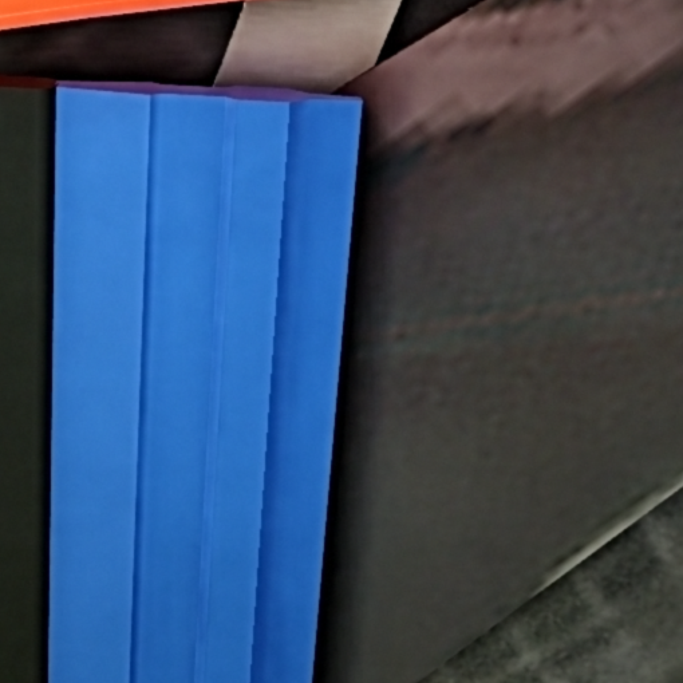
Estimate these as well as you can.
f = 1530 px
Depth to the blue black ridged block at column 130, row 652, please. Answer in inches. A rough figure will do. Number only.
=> 6
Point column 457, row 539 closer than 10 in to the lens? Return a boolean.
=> True
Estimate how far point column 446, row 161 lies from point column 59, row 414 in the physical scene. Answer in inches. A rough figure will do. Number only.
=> 2
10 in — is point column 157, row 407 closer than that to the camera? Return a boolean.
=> True
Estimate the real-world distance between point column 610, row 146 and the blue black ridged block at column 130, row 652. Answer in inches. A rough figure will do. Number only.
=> 3
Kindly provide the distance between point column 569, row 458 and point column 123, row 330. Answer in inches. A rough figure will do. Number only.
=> 2
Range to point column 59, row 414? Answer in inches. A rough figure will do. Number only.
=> 6
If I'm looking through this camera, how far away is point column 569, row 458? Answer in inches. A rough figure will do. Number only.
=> 7
